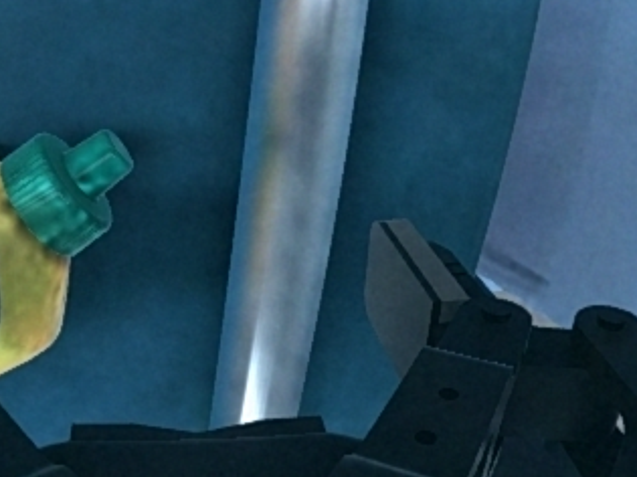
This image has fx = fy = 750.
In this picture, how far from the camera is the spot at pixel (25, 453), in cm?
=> 7.1 centimetres, roughly.
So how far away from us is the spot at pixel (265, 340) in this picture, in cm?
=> I'd estimate 21.3 centimetres.
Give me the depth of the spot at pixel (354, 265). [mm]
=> It's about 244 millimetres away.
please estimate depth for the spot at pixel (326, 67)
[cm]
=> 18.2 centimetres, roughly.
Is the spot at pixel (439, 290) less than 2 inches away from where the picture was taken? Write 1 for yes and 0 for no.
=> 0
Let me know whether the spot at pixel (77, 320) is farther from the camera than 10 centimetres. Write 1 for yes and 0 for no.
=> 1
